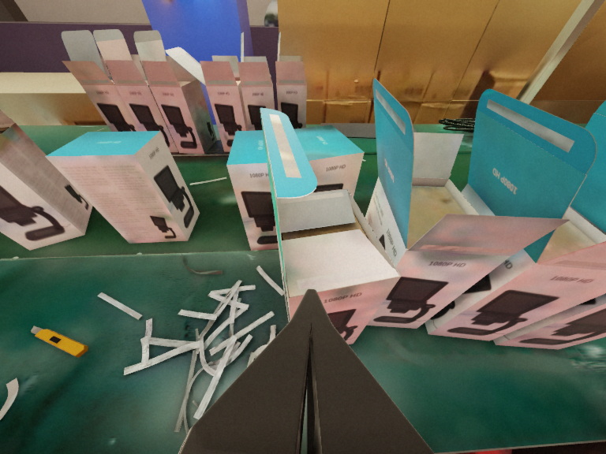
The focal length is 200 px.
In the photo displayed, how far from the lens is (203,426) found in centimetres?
3.5

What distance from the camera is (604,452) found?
319 millimetres

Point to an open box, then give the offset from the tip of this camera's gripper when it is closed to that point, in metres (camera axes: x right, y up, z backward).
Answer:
(331, 242), offset (0.027, 0.022, -0.110)

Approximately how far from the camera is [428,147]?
278mm

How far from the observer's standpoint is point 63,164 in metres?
0.353

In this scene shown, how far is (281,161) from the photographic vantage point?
12.1cm

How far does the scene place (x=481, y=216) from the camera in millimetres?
155

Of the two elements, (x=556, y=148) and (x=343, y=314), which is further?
(x=343, y=314)

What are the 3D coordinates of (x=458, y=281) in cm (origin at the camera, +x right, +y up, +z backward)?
(19.6, -6.9, -25.0)

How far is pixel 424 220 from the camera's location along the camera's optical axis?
0.843 ft

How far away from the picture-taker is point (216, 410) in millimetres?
38

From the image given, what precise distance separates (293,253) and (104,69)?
1.119 meters

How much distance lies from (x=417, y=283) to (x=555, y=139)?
18.2cm

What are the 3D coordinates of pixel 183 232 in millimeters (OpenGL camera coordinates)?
(-300, -15, -499)

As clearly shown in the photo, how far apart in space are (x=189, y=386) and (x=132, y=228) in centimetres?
37.5

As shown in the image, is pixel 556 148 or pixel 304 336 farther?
pixel 556 148

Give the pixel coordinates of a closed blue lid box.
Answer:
(126, 187)

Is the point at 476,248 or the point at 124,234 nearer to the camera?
the point at 476,248

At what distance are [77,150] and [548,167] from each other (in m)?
0.642
